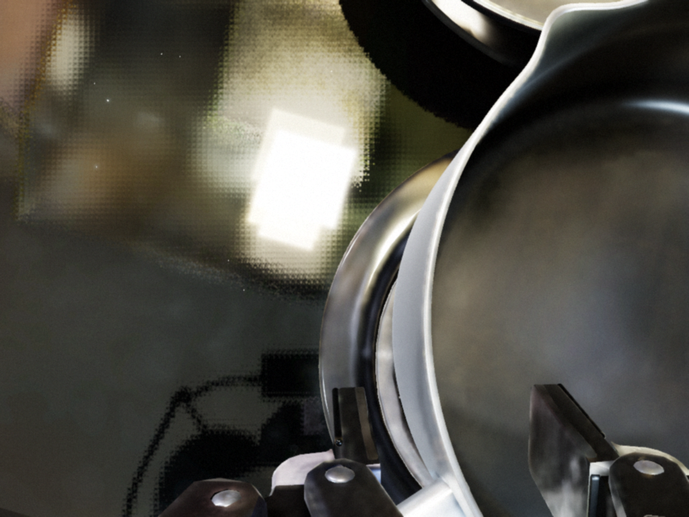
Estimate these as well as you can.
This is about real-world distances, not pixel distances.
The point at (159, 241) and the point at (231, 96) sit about 6.9cm from each other.
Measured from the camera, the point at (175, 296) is 30.0cm away.
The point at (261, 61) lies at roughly 31.7cm from the camera.
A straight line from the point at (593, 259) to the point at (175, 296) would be 16.8cm long.
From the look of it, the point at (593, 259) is 29.0cm from the camera.
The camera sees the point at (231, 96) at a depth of 31.4cm.
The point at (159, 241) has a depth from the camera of 30.3cm.
